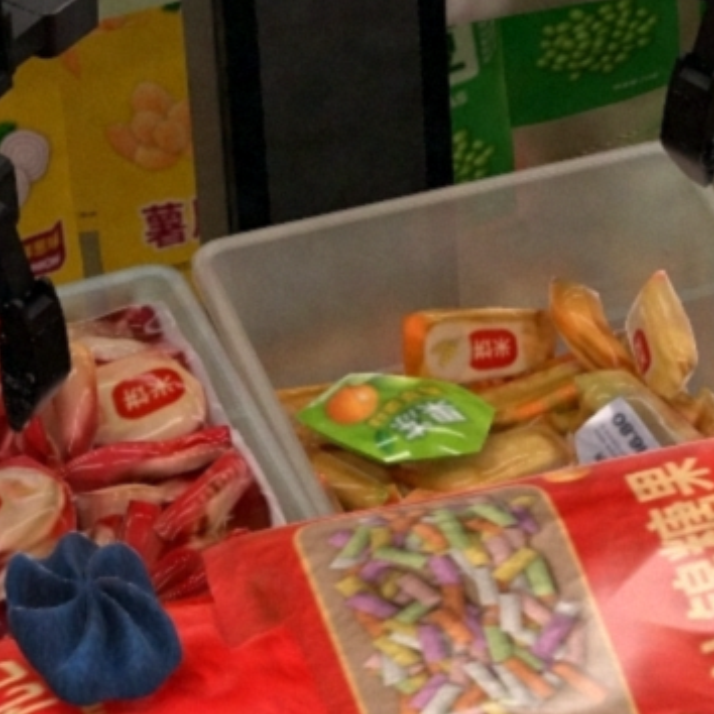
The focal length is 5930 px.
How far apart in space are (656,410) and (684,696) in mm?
432

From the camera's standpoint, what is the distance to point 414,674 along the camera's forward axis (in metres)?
2.926

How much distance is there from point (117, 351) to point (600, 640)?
0.440 meters

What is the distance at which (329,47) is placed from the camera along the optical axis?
3634mm

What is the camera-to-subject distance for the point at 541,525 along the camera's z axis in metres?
3.039

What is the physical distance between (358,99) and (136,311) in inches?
15.12

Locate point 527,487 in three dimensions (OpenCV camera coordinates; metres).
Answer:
(0.089, 0.068, 3.078)

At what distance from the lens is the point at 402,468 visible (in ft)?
10.987

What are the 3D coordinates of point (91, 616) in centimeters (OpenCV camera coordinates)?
(-13.0, 12.7, 290.0)

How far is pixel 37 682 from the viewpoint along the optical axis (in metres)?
2.933

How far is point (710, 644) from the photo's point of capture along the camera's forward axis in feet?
9.731

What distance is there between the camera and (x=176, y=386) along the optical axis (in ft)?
10.678

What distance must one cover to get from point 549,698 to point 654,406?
45.3 cm

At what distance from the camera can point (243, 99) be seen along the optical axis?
11.935 feet
